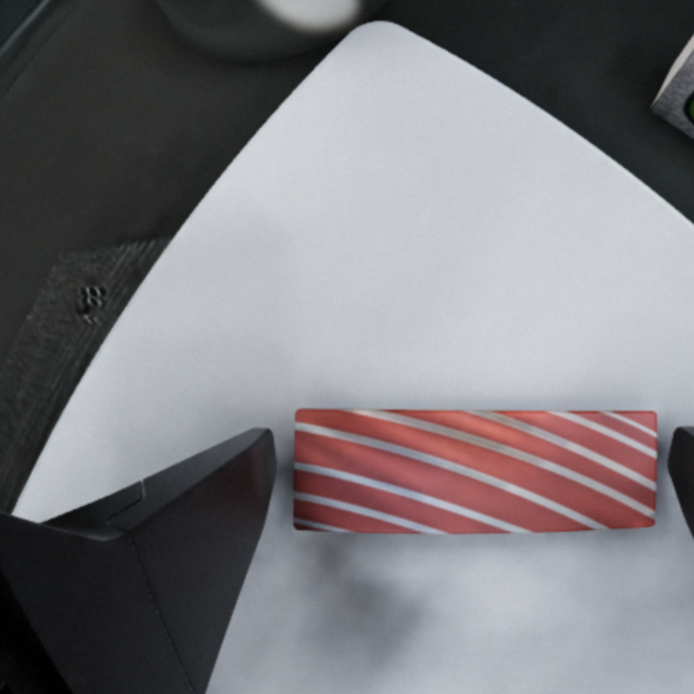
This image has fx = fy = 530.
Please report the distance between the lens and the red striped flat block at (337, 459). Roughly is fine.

roughly 10 centimeters

